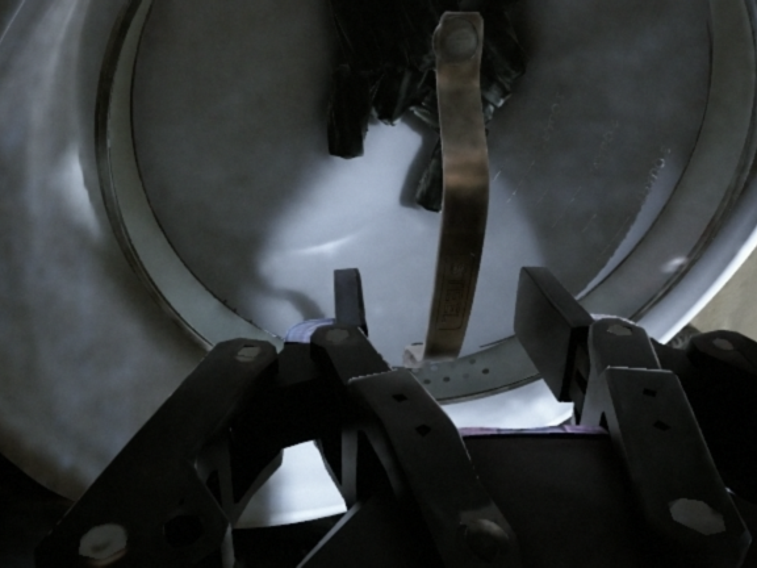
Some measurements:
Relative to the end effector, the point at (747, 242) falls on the right.
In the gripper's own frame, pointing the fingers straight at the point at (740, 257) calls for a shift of 13.4 cm to the right and 1.2 cm down.
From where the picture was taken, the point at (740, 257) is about 23.2 cm away.
